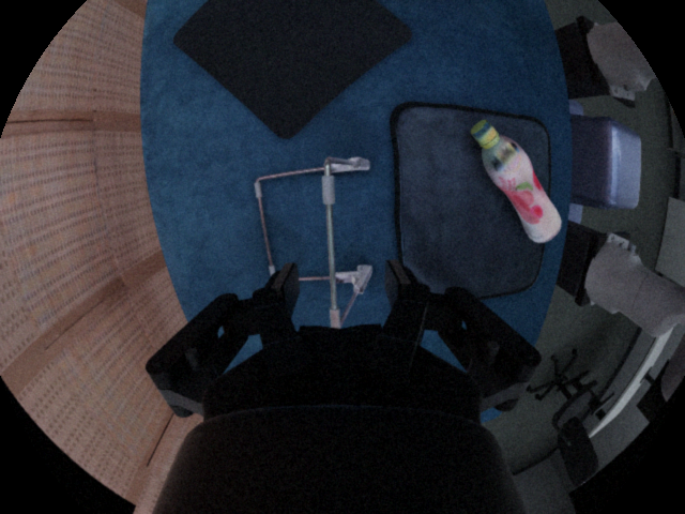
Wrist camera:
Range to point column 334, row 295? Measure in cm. 19.4 cm.
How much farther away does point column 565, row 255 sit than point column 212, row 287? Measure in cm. 6.9 cm.
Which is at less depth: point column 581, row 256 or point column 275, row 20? Point column 275, row 20.
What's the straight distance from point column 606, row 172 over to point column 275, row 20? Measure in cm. 67.4 cm.
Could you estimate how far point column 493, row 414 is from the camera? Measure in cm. 54.6 cm.
